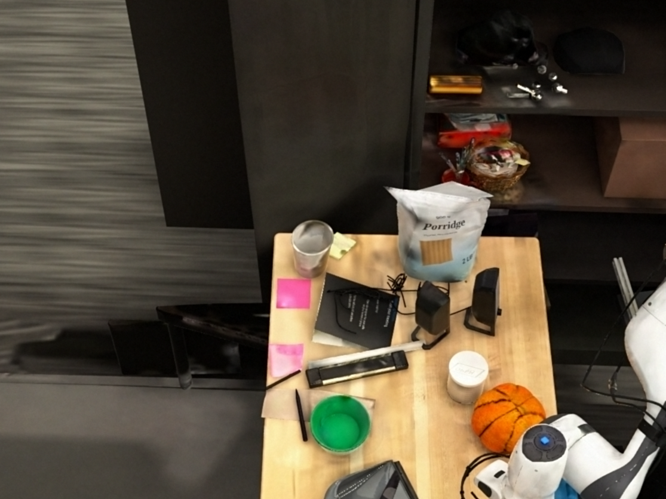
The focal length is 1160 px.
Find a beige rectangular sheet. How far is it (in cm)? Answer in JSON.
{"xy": [279, 399], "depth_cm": 240.4}
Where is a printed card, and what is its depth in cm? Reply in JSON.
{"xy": [372, 322], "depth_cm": 249.2}
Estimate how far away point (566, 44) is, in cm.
269.8
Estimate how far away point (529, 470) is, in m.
1.837
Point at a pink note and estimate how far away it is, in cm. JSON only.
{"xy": [289, 292], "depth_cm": 255.6}
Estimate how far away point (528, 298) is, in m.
2.532
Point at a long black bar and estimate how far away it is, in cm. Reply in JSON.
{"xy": [395, 362], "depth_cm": 243.1}
